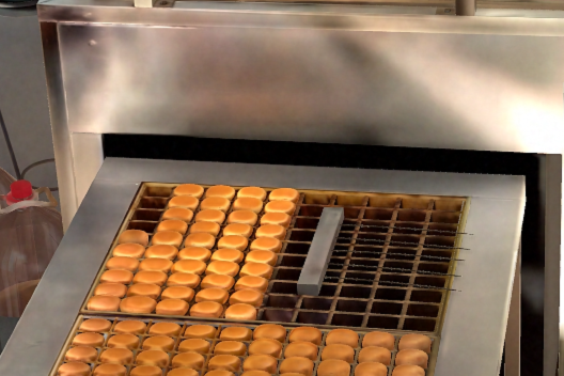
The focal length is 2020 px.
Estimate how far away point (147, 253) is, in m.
3.917
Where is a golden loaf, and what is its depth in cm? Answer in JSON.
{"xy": [237, 243], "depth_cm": 392.3}
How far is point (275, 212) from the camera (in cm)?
401.8
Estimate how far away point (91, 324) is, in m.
3.718
